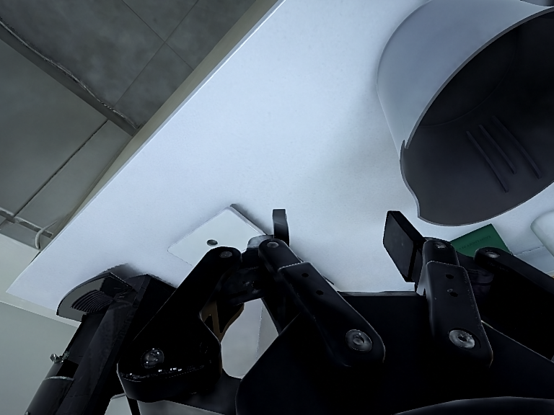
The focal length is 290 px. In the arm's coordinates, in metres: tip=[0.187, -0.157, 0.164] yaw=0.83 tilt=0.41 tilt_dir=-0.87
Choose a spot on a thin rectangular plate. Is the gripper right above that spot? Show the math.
Thin rectangular plate: at (249, 224)
Spot straight below the gripper: (317, 71)
Gap right in the image ≈ -0.091 m
Gap up in the image ≈ -0.246 m
Image right, in the arm's axes = (cos(yaw), sin(yaw)) = (cos(0.83), sin(0.83)) = (0.675, 0.738)
Image up, in the arm's axes = (-sin(yaw), cos(yaw)) = (-0.738, 0.675)
Move = gap right * image right + gap up * image up = -0.091 * (0.675, 0.738) + (-0.246) * (-0.738, 0.675) = (0.120, -0.233) m
Goal = tip + move = (0.187, -0.157) + (0.120, -0.233) = (0.307, -0.390) m
Length of the move = sqrt(0.120^2 + (-0.233)^2) = 0.262 m
Lined up (within 0.02 m)? 0.262 >= 0.02, so no
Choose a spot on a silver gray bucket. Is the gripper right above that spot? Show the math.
Silver gray bucket: at (481, 103)
Spot straight below the gripper: (317, 71)
Gap right in the image ≈ 0.198 m
Gap up in the image ≈ -0.027 m
Image right, in the arm's axes = (cos(yaw), sin(yaw)) = (cos(0.83), sin(0.83)) = (0.675, 0.738)
Image up, in the arm's axes = (-sin(yaw), cos(yaw)) = (-0.738, 0.675)
Move = gap right * image right + gap up * image up = 0.198 * (0.675, 0.738) + (-0.027) * (-0.738, 0.675) = (0.154, 0.128) m
Goal = tip + move = (0.187, -0.157) + (0.154, 0.128) = (0.341, -0.029) m
Length of the move = sqrt(0.154^2 + 0.128^2) = 0.200 m
Lined up (within 0.02 m)? 0.200 >= 0.02, so no
